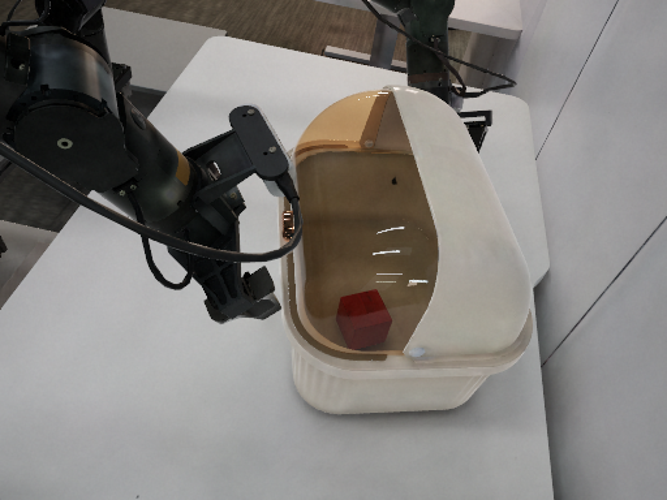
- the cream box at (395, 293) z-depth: 44cm.
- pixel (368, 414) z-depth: 59cm.
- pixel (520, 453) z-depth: 59cm.
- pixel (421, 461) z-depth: 57cm.
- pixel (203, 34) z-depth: 169cm.
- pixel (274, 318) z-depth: 67cm.
